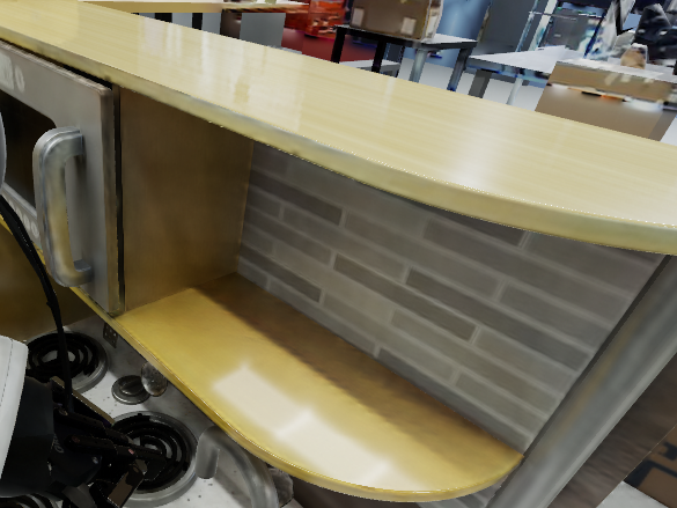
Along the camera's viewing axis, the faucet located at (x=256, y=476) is 330mm out.
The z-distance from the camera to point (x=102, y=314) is 360mm.
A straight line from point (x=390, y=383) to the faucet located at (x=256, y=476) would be 114mm long.
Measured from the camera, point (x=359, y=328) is 390mm away.
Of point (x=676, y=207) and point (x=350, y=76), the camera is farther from point (x=350, y=76).
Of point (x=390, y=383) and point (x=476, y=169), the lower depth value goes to point (x=476, y=169).
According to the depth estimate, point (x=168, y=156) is 343mm from the camera.
